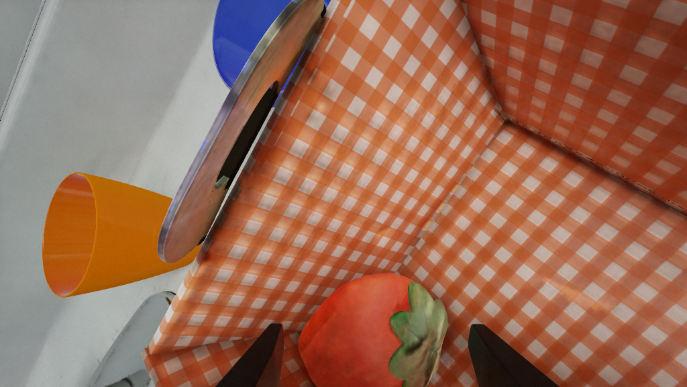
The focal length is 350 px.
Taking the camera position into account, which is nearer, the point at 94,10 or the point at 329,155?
the point at 329,155

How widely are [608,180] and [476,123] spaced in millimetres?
54

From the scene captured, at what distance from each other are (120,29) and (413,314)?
29.0 centimetres

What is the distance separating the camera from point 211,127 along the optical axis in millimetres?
69

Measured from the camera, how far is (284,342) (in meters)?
0.153

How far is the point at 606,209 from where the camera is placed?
0.133 metres

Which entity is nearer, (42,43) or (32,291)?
(42,43)

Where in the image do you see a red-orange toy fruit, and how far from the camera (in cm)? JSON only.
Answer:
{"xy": [351, 322], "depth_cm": 12.3}

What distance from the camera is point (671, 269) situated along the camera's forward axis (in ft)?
0.398

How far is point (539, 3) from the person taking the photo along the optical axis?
92 mm

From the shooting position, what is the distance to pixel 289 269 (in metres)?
0.137

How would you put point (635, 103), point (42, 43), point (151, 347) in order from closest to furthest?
point (635, 103)
point (151, 347)
point (42, 43)

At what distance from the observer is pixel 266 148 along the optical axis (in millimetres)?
107

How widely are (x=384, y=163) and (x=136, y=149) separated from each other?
0.290m

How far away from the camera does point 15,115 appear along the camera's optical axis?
253mm

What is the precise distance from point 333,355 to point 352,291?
2.3 centimetres

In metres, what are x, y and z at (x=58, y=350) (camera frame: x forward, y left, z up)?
(0.382, 0.314, -0.172)

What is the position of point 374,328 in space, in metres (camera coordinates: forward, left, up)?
(0.122, -0.011, -0.047)
